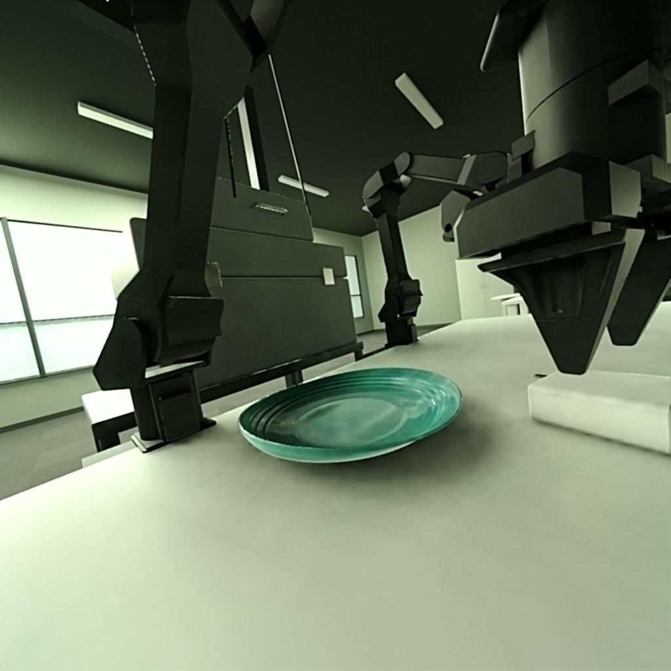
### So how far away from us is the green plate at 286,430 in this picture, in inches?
Its depth is about 8.5 inches.

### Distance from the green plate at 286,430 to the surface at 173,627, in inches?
My estimate is 5.2 inches.

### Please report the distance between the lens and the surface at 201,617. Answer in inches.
3.4 inches from the camera.

